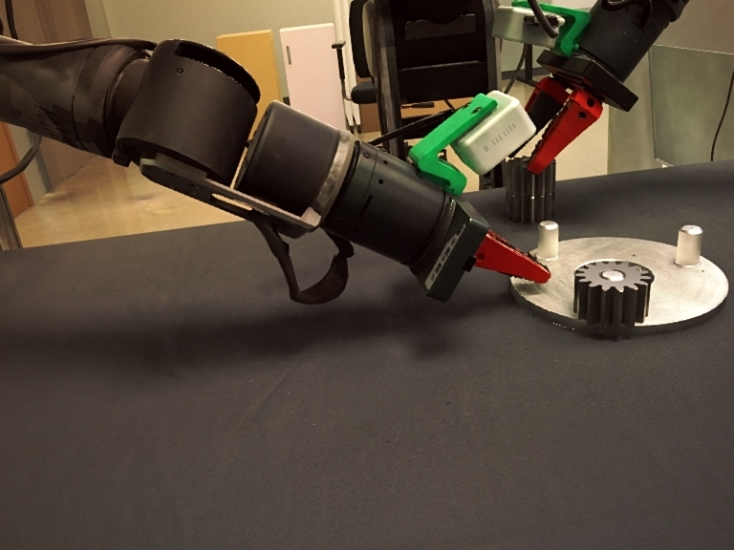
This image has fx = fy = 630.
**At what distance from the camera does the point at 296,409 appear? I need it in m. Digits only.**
0.340

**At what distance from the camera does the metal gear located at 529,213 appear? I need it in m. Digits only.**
0.547

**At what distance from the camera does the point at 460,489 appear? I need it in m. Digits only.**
0.275

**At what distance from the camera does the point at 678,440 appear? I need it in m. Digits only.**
0.288

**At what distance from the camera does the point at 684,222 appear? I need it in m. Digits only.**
0.518

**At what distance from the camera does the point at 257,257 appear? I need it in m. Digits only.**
0.545

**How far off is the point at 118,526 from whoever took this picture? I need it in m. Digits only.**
0.275

